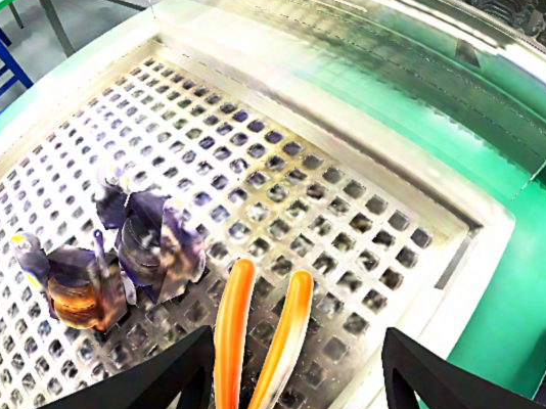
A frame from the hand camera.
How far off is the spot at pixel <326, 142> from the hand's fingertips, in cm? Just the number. 15.1
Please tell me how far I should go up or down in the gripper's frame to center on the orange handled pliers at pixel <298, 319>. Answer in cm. down: 1.9
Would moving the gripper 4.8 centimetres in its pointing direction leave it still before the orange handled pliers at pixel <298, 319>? No.
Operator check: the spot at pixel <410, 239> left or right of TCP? right
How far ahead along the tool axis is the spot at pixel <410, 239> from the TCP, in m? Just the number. 0.092
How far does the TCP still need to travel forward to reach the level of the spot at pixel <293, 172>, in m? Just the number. 0.134
